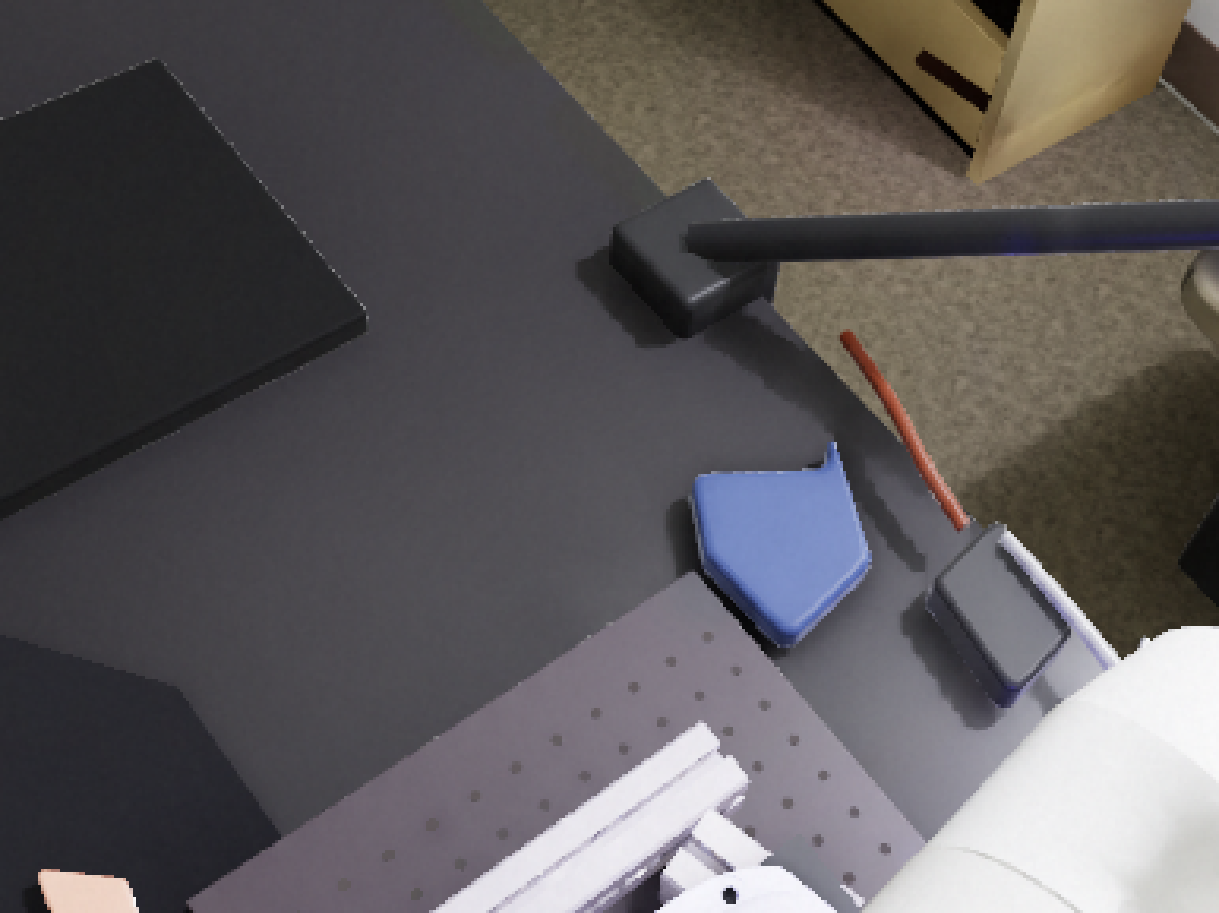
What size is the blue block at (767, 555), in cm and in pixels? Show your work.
True size ≈ 9.3 cm
Edges: (704, 571), (861, 532)
Size in the image = sqrt((861 - 704)^2 + (571 - 532)^2) = 162 px
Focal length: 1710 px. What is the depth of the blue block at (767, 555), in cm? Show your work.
Distance from the camera = focal length * true size / size in the image = 1710 * 9.3 / 162 = 98.2 cm
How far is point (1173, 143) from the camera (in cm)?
228.6
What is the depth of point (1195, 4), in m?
2.23
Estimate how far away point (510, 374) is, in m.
1.03
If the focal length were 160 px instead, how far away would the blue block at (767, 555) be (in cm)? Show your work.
Distance from the camera = focal length * true size / size in the image = 160 * 9.3 / 162 = 9.2 cm
